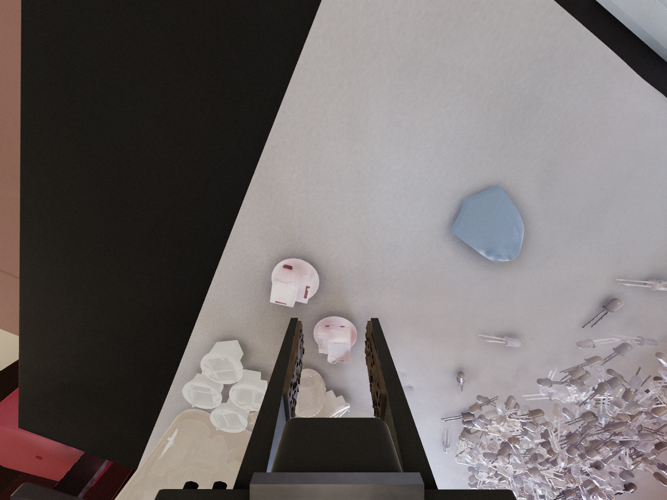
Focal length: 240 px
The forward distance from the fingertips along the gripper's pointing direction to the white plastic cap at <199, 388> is 1.5 centimetres.
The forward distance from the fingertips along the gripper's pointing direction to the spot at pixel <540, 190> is 1.3 centimetres.
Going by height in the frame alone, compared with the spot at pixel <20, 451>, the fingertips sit higher.
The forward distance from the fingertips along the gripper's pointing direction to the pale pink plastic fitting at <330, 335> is 0.7 centimetres.
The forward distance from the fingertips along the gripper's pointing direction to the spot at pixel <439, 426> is 1.4 centimetres.
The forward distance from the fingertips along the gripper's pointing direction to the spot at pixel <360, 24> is 1.9 centimetres.
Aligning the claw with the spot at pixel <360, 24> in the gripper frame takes 1.1 centimetres right and 15.0 centimetres up.
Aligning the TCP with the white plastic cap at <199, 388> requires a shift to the left.
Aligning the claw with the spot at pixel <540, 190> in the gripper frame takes 10.4 centimetres right and 8.3 centimetres up.
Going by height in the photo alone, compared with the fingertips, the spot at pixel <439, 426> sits lower.
